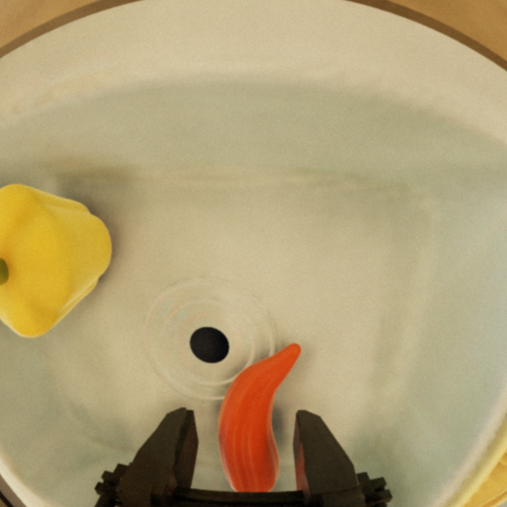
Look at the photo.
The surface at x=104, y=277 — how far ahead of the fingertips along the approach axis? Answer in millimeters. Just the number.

13

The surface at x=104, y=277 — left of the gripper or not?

yes

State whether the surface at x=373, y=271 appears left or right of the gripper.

right

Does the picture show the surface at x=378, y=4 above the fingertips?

yes

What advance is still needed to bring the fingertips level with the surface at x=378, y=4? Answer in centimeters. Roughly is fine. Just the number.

6

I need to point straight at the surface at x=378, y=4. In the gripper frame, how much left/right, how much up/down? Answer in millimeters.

right 104, up 280

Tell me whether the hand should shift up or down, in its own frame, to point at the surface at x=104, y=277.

up

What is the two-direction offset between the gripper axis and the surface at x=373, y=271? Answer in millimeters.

right 54, up 69

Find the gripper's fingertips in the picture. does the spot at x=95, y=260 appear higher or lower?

higher

